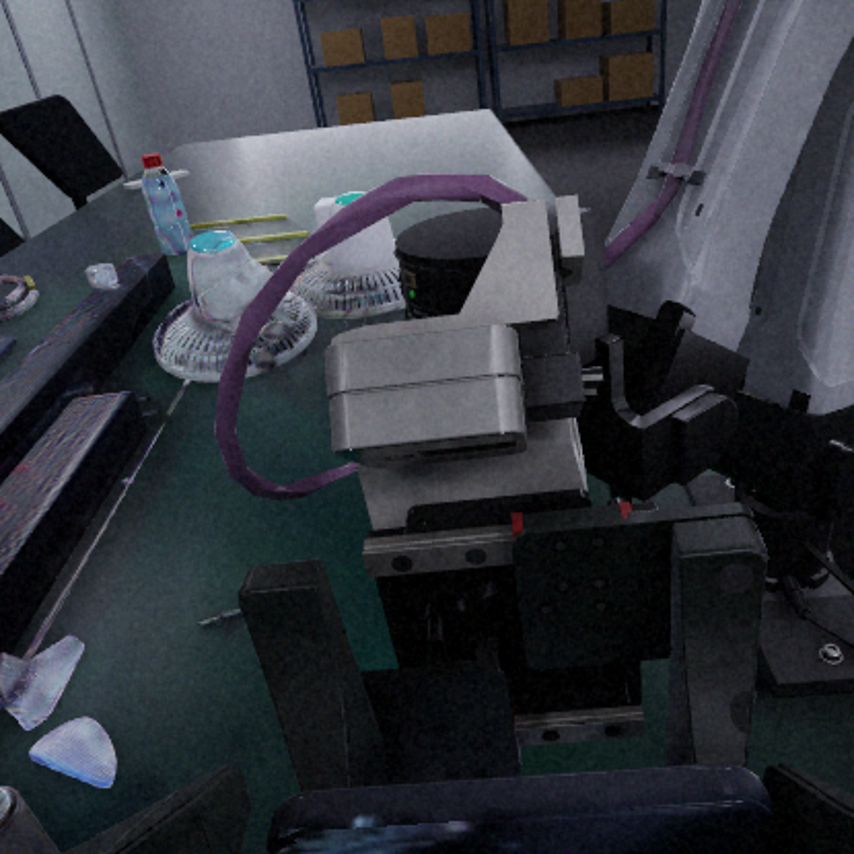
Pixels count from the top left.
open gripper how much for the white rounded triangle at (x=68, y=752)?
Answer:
Around 1.5 in across.
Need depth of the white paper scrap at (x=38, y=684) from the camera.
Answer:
Its depth is about 19.2 in.
